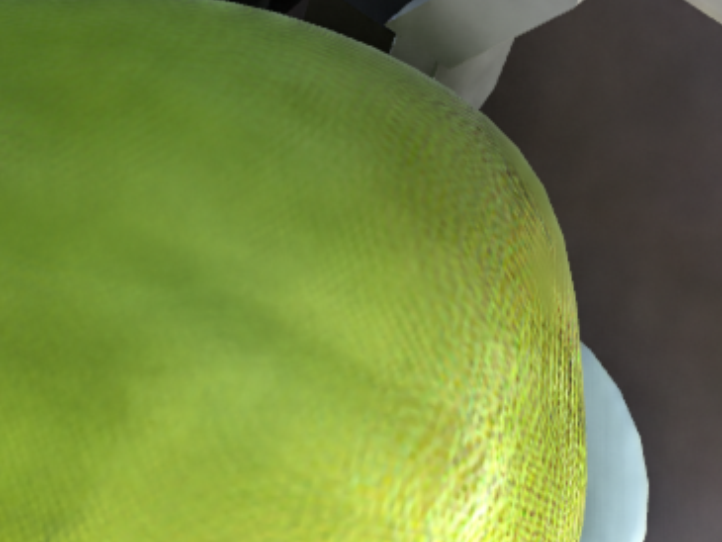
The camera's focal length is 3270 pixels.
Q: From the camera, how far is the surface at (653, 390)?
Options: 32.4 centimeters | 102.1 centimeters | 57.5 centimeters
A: 32.4 centimeters
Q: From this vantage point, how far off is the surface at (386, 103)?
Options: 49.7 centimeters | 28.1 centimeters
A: 28.1 centimeters
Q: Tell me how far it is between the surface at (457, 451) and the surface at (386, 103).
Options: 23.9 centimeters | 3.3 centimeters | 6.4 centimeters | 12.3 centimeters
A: 3.3 centimeters
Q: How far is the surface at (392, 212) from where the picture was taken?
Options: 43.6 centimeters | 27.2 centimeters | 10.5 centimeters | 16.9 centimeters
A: 27.2 centimeters
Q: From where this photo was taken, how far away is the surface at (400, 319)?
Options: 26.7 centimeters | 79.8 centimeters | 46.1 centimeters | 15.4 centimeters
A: 26.7 centimeters
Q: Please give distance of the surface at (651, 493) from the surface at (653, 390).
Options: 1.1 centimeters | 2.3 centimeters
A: 1.1 centimeters
